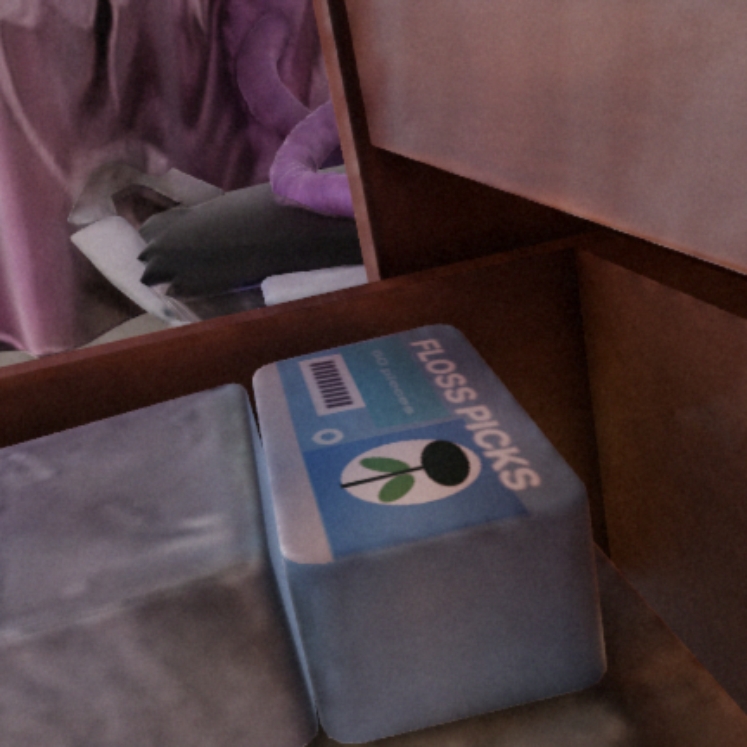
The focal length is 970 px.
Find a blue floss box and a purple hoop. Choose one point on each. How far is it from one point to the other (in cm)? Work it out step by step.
Blue floss box: pixel (486, 616), depth ≈ 14.7 cm
Purple hoop: pixel (306, 156), depth ≈ 84.0 cm
Offset in the image plane ≈ 23.5 cm
Depth offset = 84.0 - 14.7 = 69.3 cm
Distance = √(offset in the image plane² + depth offset²) = √(23.5² + 69.3²) = 73.2 cm
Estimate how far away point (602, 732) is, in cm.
14.5
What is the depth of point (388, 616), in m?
0.144
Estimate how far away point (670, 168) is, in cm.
8.9
